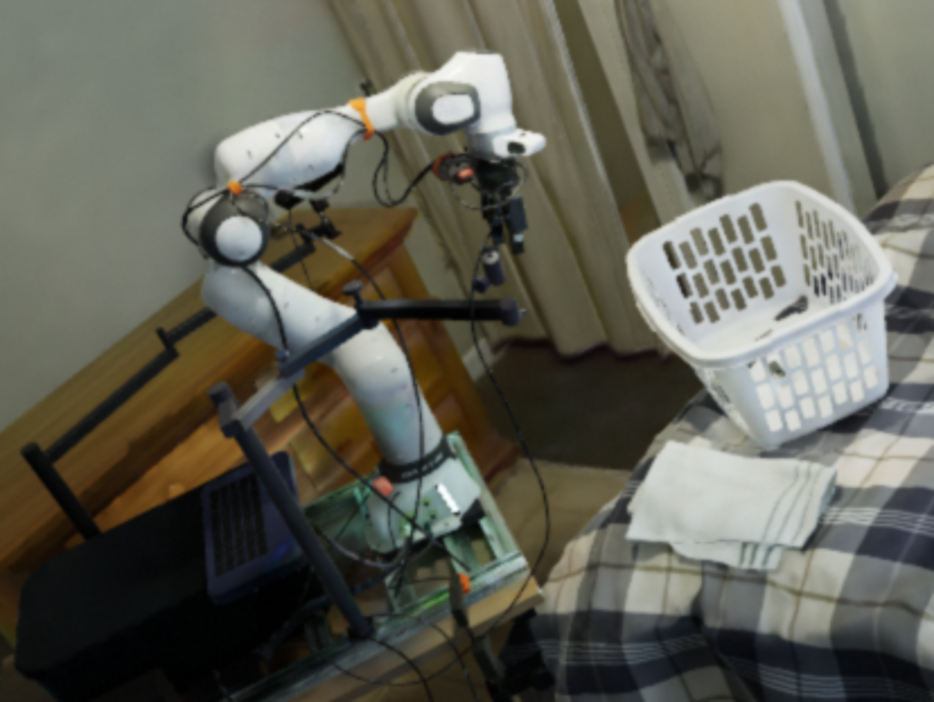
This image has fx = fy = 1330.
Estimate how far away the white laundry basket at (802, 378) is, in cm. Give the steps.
True size ≈ 40.5 cm
Edge pixels: (684, 360), (881, 250)
Apparent size = sqrt((881 - 684)^2 + (360 - 250)^2) = 226 px
Depth = focal length * true size / apparent size = 1330 * 40.5 / 226 = 238.3 cm
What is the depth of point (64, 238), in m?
3.335
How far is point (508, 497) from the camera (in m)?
3.827
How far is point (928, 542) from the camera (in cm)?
203.3
